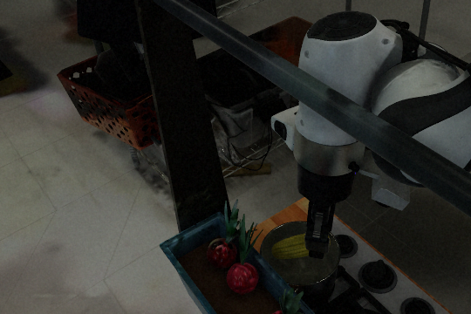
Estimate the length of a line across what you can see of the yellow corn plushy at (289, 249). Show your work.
True size ≈ 3.1 cm
Opposite edges: (287, 238), (291, 258)
Apparent size = √((291 − 287)² + (258 − 238)²) = 20 px
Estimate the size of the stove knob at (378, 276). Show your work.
True size ≈ 4.7 cm
Opposite edges: (367, 264), (388, 287)
Apparent size = √((388 − 367)² + (287 − 264)²) = 31 px
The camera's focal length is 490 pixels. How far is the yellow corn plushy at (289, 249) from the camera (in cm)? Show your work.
Distance from the camera = focal length × true size ÷ apparent size = 490 × 3.1 ÷ 20 = 76.0 cm
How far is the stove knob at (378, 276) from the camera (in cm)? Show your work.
Distance from the camera = focal length × true size ÷ apparent size = 490 × 4.7 ÷ 31 = 74.3 cm
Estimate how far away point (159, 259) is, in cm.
158.7
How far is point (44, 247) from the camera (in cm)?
166.9
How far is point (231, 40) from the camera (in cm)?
39.6
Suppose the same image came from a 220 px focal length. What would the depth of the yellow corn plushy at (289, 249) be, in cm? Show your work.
Distance from the camera = focal length × true size ÷ apparent size = 220 × 3.1 ÷ 20 = 34.1 cm
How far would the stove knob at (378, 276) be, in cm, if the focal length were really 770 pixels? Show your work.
Distance from the camera = focal length × true size ÷ apparent size = 770 × 4.7 ÷ 31 = 116.7 cm
